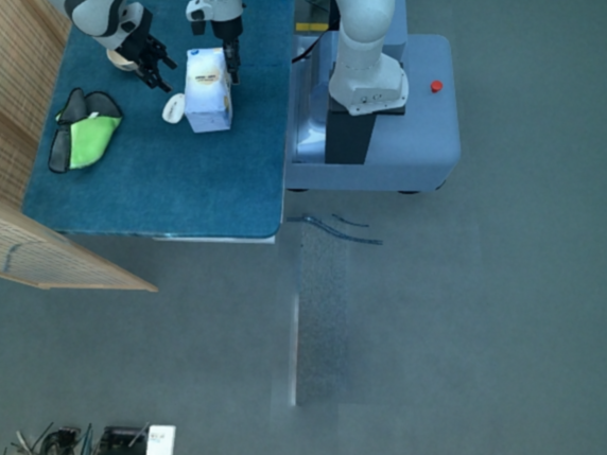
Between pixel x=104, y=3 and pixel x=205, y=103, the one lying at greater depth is pixel x=205, y=103.
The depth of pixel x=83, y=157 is 1.099 meters.
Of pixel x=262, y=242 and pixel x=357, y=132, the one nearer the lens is pixel x=357, y=132.
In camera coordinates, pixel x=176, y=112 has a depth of 1.154 meters.
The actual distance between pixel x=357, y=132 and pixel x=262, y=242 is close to 0.707 meters.
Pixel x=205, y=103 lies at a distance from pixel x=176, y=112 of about 0.130 meters.
